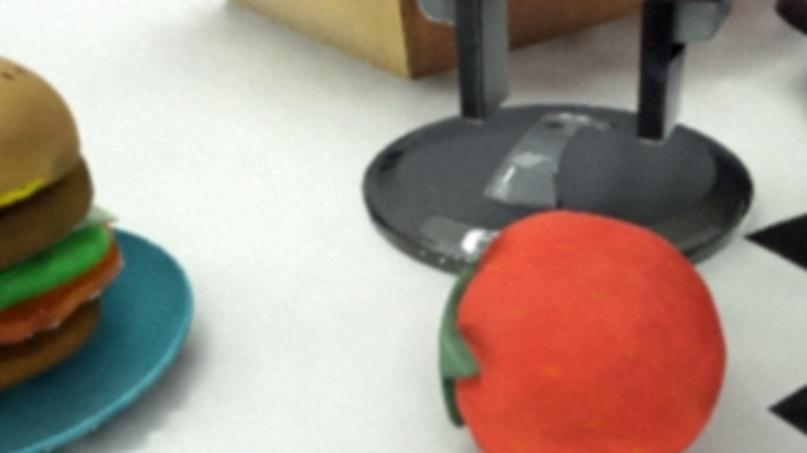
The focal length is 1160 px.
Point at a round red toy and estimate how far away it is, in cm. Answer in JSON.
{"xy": [544, 350], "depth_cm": 20.0}
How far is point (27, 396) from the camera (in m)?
0.25
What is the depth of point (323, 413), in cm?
24.6
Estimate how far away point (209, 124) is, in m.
0.39
